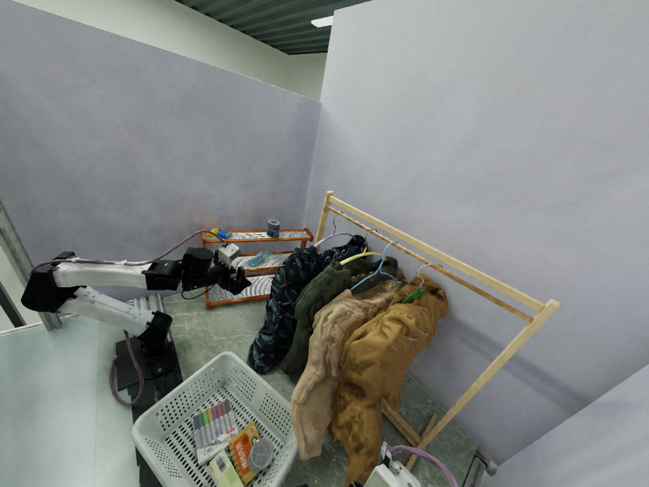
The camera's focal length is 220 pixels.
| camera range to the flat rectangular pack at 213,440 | 0.569 metres |
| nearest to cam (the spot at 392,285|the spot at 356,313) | The spot at 356,313 |
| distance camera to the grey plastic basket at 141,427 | 0.504 metres |
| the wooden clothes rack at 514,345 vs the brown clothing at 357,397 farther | The brown clothing |
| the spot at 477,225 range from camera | 0.630 metres |
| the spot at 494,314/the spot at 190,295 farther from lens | The spot at 190,295 |
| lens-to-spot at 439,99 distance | 0.655 metres |
